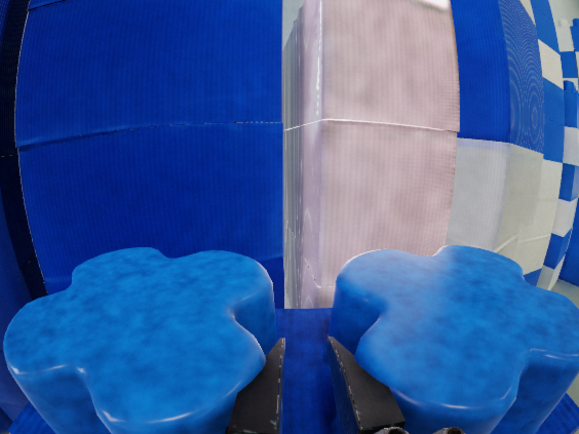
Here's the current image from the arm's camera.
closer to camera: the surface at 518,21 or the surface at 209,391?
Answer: surface at 209,391
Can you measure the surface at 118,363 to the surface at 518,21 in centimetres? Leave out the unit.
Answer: 60.3
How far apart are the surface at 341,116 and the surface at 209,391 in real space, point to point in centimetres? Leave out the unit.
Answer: 20.4
